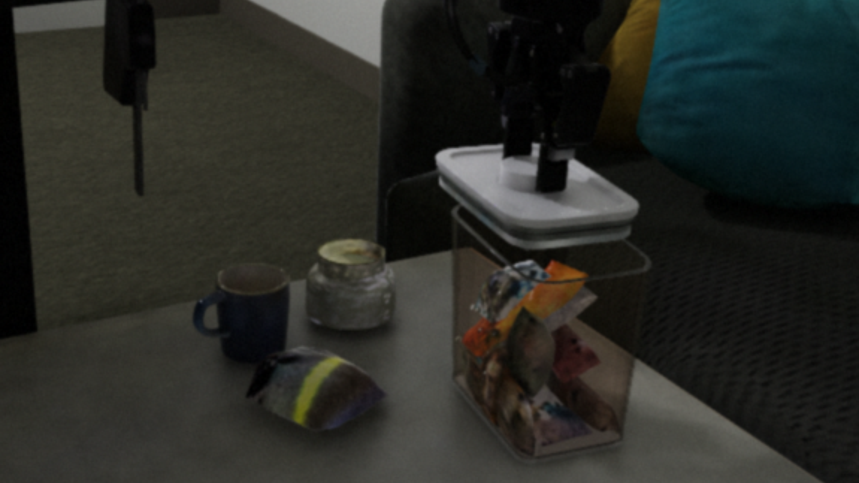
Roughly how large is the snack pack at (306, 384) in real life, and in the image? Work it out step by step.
Actual size ≈ 8.7 cm
Opposite edges: (260, 361), (362, 412)
Size in the image = √((362 − 260)² + (412 − 361)²) = 114 px
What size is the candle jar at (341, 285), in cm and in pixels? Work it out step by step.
Actual size ≈ 7.8 cm
Opposite edges: (306, 285), (395, 285)
Size in the image = 395 − 306 = 89 px
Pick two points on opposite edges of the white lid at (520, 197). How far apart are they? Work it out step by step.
Actual size ≈ 12.7 cm
Opposite edges: (455, 199), (627, 194)
Size in the image = √((627 − 455)² + (199 − 194)²) = 172 px
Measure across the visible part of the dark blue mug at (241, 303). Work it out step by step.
Actual size ≈ 8.2 cm
Opposite edges: (241, 265), (241, 361)
Size in the image = 361 − 265 = 96 px
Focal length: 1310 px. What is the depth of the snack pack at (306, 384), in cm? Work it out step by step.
Distance from the camera = focal length × actual size ÷ size in the image = 1310 × 8.7 ÷ 114 = 100.0 cm
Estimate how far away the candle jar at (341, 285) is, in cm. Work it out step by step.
Distance from the camera = focal length × actual size ÷ size in the image = 1310 × 7.8 ÷ 89 = 114.8 cm
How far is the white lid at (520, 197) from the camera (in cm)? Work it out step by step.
Distance from the camera = focal length × actual size ÷ size in the image = 1310 × 12.7 ÷ 172 = 96.7 cm
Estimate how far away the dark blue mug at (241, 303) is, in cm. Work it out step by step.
Distance from the camera = focal length × actual size ÷ size in the image = 1310 × 8.2 ÷ 96 = 111.9 cm
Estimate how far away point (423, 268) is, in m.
1.278
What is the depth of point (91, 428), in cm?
97.3
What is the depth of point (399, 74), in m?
1.654
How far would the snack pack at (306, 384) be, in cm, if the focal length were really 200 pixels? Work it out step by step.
Distance from the camera = focal length × actual size ÷ size in the image = 200 × 8.7 ÷ 114 = 15.3 cm
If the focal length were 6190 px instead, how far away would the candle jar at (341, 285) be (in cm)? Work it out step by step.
Distance from the camera = focal length × actual size ÷ size in the image = 6190 × 7.8 ÷ 89 = 542.5 cm
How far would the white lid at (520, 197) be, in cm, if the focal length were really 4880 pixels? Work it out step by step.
Distance from the camera = focal length × actual size ÷ size in the image = 4880 × 12.7 ÷ 172 = 360.3 cm
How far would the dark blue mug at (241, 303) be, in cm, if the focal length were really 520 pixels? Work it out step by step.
Distance from the camera = focal length × actual size ÷ size in the image = 520 × 8.2 ÷ 96 = 44.4 cm
